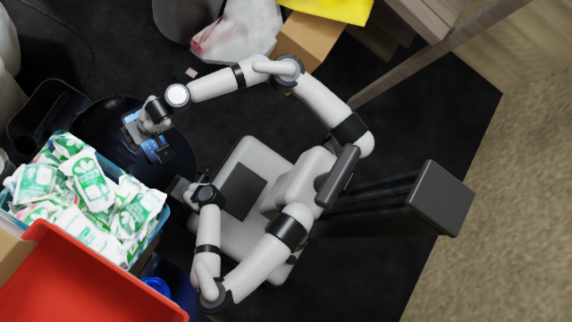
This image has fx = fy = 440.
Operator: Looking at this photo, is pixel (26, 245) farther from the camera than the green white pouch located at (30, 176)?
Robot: no
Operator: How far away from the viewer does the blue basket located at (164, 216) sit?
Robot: about 1144 mm
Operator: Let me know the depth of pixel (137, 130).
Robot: about 1189 mm
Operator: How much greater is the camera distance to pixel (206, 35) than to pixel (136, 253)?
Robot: about 642 mm
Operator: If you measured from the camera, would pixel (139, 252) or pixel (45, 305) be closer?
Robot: pixel (45, 305)
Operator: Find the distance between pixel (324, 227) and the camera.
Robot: about 1367 mm
